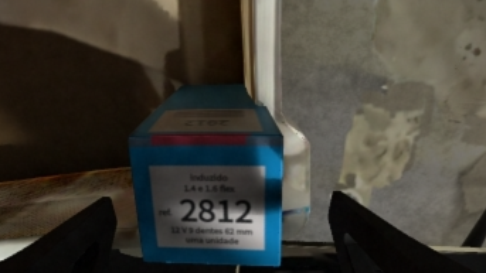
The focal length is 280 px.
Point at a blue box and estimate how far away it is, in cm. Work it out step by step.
Pixel: (190, 177)
Edges: (132, 174), (283, 174)
Size in the image = 283 - 132 = 151 px
Actual size ≈ 6.2 cm
Depth = focal length * actual size / size in the image = 280 * 6.2 / 151 = 11.5 cm
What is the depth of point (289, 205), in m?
0.17
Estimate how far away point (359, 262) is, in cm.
9.2
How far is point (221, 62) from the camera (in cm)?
23.3
